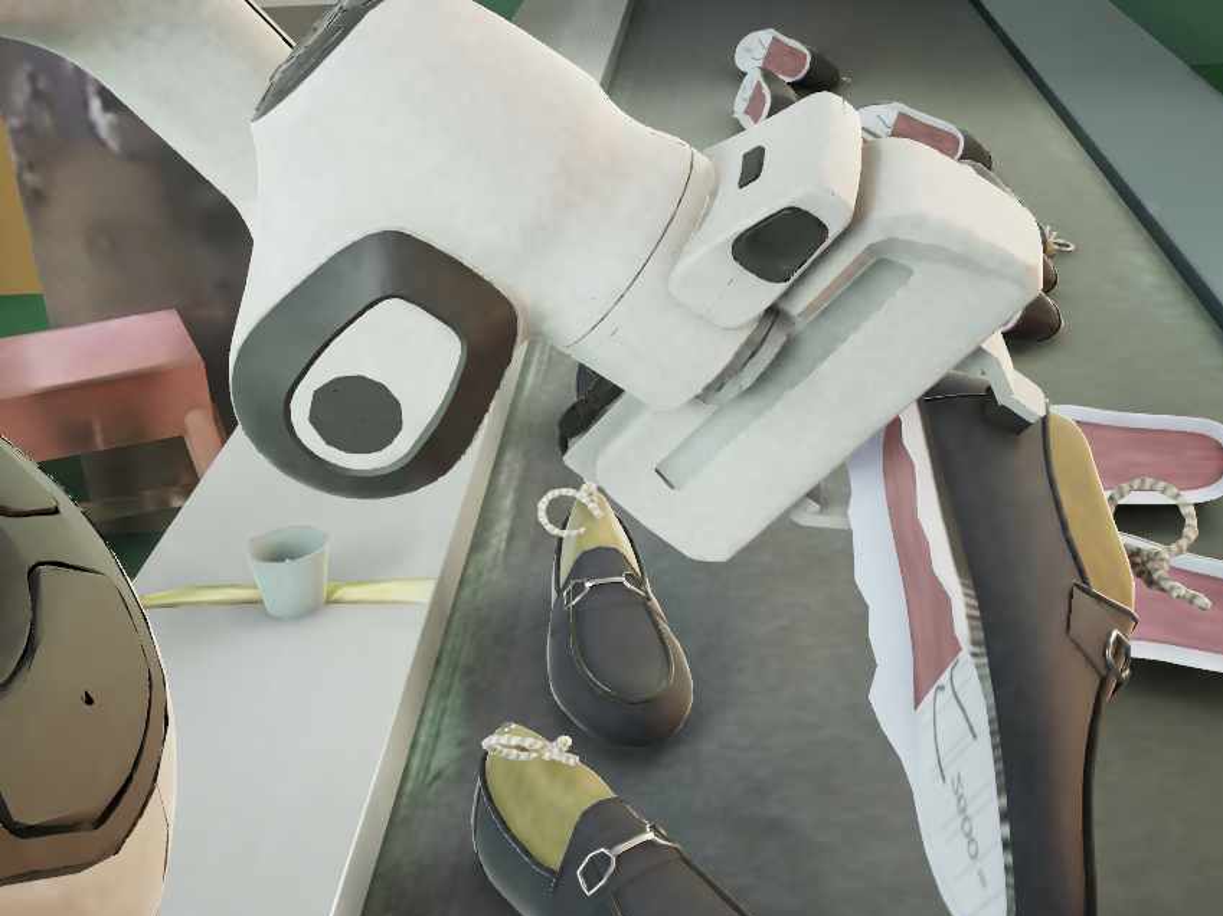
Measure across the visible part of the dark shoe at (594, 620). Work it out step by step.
True span ≈ 7.3 cm
Endpoints: (547, 641), (652, 596)
Apparent span = sqrt((652 - 547)^2 + (641 - 596)^2) = 114 px
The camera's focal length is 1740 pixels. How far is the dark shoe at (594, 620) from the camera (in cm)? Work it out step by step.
Distance = focal length * true span / apparent span = 1740 * 7.3 / 114 = 111.4 cm
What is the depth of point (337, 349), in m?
0.59
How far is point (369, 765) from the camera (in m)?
0.98
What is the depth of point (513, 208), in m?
0.58
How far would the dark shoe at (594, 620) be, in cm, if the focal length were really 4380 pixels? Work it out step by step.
Distance = focal length * true span / apparent span = 4380 * 7.3 / 114 = 280.5 cm
